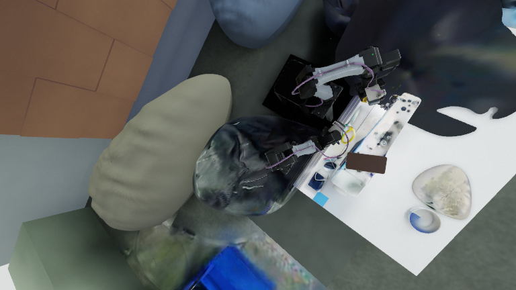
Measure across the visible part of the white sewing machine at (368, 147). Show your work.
Physical size ≈ 49.9 cm
Edges: (340, 187), (407, 93)
Size in the image = √((407 - 340)² + (187 - 93)²) = 115 px
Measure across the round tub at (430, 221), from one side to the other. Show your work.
Physical size ≈ 12.1 cm
Edges: (421, 232), (427, 208)
Size in the image = √((427 - 421)² + (232 - 208)²) = 25 px
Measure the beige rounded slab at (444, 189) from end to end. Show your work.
Physical size ≈ 23.5 cm
Edges: (434, 210), (456, 166)
Size in the image = √((456 - 434)² + (210 - 166)²) = 49 px
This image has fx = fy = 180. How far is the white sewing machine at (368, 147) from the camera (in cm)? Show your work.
Distance from the camera = focal length · physical size / size in the image = 180 · 49.9 / 115 = 78.1 cm
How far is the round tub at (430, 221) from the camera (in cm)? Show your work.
Distance from the camera = focal length · physical size / size in the image = 180 · 12.1 / 25 = 87.1 cm
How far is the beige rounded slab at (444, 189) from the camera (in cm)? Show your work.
Distance from the camera = focal length · physical size / size in the image = 180 · 23.5 / 49 = 86.3 cm
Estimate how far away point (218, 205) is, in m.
1.665
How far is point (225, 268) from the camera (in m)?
1.948
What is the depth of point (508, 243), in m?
1.316
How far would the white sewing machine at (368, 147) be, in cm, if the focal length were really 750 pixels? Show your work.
Distance from the camera = focal length · physical size / size in the image = 750 · 49.9 / 115 = 325.4 cm
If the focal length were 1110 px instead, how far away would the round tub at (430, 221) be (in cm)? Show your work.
Distance from the camera = focal length · physical size / size in the image = 1110 · 12.1 / 25 = 537.2 cm
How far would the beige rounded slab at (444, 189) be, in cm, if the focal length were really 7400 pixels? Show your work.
Distance from the camera = focal length · physical size / size in the image = 7400 · 23.5 / 49 = 3549.0 cm
